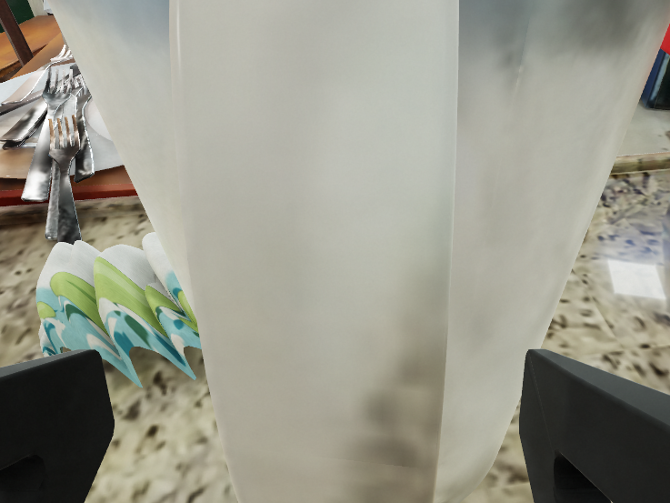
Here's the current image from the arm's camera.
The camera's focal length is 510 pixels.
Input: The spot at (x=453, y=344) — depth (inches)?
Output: The camera is 5.1 in from the spot at (x=453, y=344).
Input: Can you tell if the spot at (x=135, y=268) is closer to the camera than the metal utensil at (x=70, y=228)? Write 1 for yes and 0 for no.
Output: 1
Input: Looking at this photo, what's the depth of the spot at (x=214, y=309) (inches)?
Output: Looks like 2.0 in.
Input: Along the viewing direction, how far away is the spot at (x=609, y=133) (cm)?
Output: Roughly 10.4 cm.
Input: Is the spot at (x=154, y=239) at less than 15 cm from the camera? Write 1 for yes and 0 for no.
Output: 0
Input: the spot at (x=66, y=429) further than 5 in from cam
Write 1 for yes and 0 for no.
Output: 0
